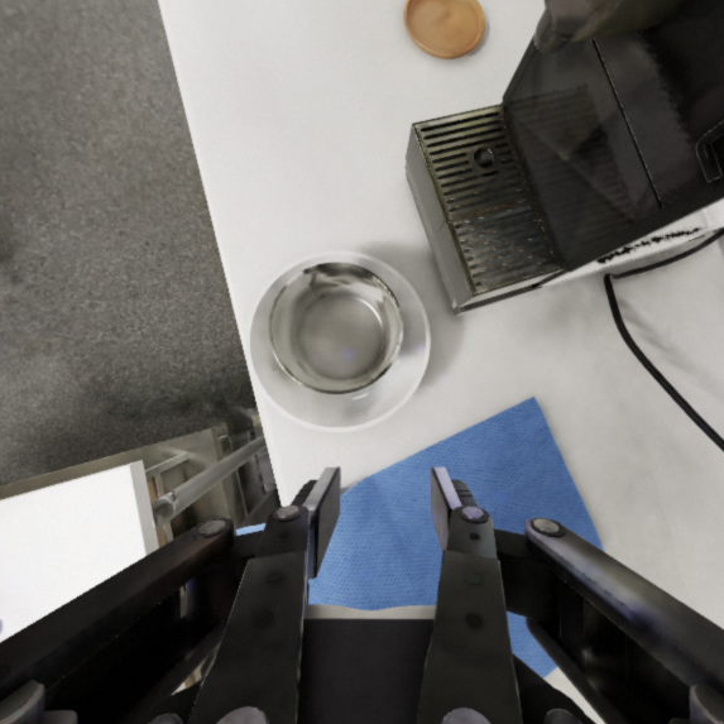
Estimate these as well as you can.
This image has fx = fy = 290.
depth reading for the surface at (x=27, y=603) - 46.7 cm
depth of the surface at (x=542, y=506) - 29.0 cm
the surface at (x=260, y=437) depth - 98.4 cm
